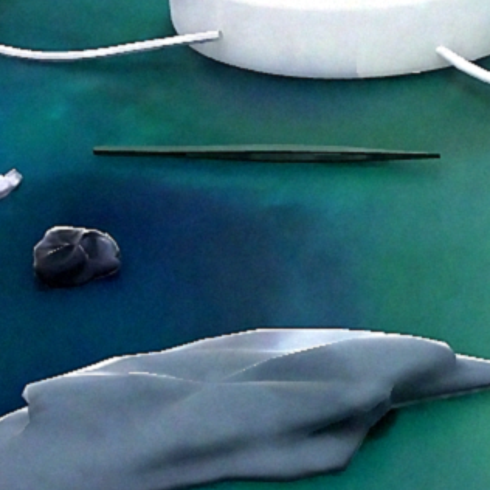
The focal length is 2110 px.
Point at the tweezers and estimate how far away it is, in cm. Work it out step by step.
Pixel: (304, 151)
Edges: (93, 153), (426, 153)
Size in pixels = 426 - 93 = 333 px
Physical size ~ 11.5 cm
Distance from the camera = focal length * physical size / size in pixels = 2110 * 11.5 / 333 = 72.9 cm
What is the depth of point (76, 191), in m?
0.69
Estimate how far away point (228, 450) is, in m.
0.54
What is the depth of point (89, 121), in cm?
74.6
